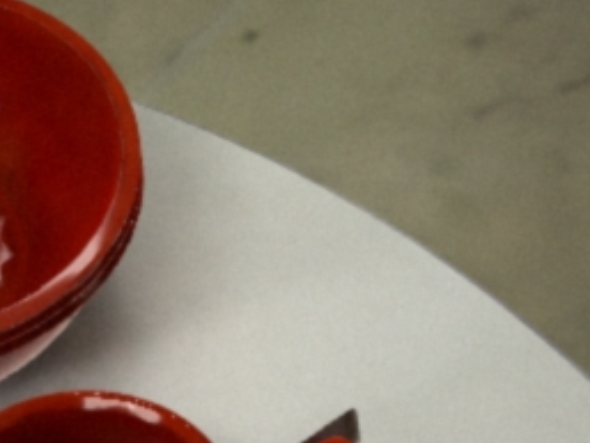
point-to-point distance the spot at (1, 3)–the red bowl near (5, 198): 68 millimetres
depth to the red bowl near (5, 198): 862 millimetres
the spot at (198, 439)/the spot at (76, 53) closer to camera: the spot at (198, 439)
